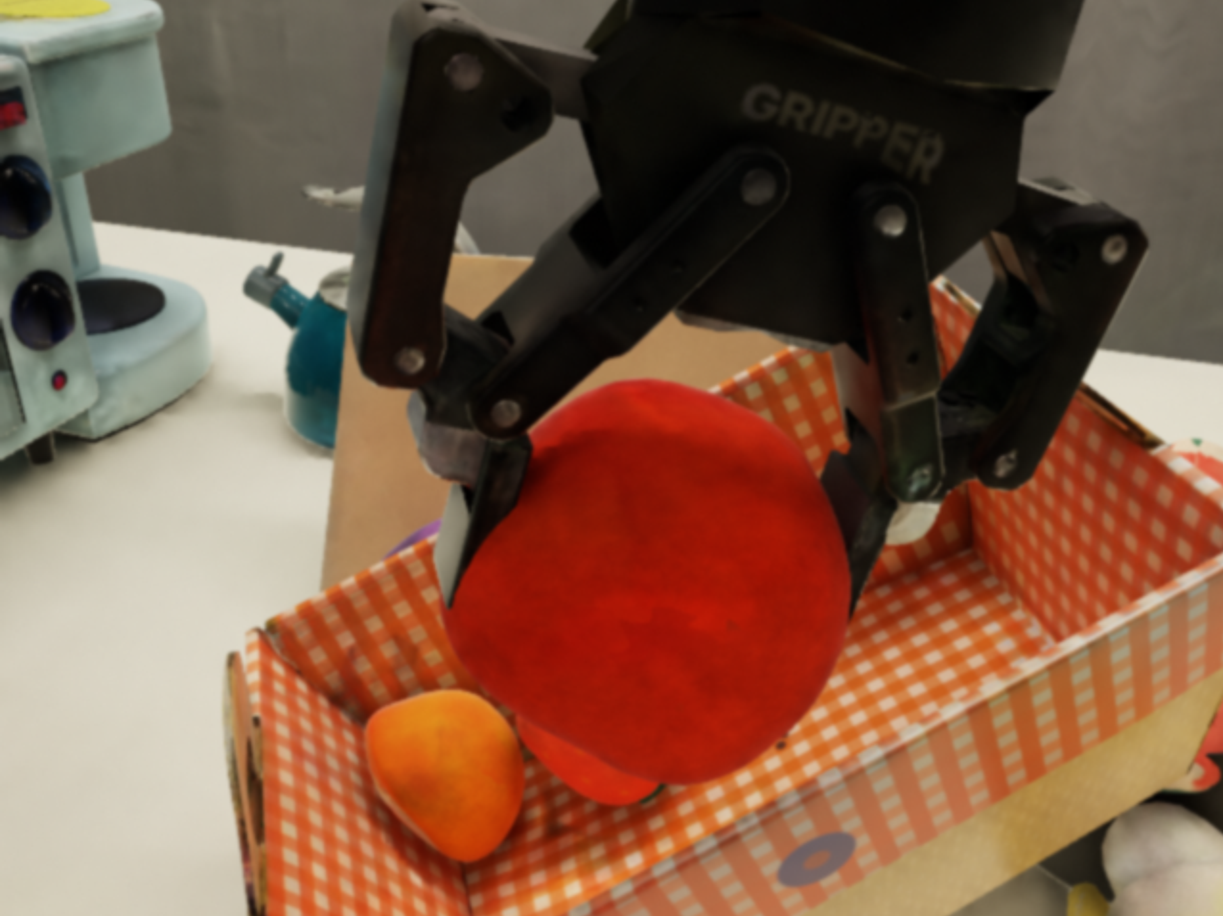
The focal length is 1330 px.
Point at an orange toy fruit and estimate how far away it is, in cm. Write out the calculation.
Pixel: (449, 800)
Edges: (423, 693), (478, 860)
Span in pixels = sqrt((478 - 423)**2 + (860 - 693)**2) = 176 px
Actual span ~ 5.6 cm
Depth = focal length * actual span / span in pixels = 1330 * 5.6 / 176 = 42.3 cm
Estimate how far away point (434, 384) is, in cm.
22.6
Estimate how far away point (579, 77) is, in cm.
21.2
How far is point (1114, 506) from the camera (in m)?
0.367
